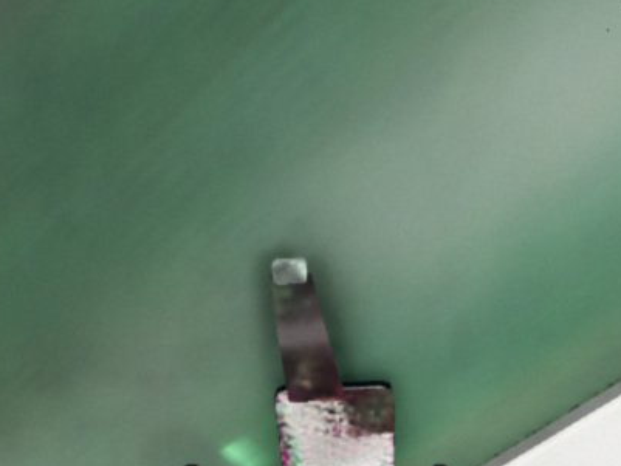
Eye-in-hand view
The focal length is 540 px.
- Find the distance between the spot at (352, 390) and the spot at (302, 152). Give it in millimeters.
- Around 66 millimeters
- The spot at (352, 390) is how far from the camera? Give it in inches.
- Around 5.8 inches
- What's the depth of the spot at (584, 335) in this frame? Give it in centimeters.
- Around 14.2 centimeters
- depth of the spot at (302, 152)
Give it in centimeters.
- Around 12.7 centimeters
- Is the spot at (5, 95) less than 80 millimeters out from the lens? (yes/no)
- No
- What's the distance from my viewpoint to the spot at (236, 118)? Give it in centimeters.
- Around 12.5 centimeters
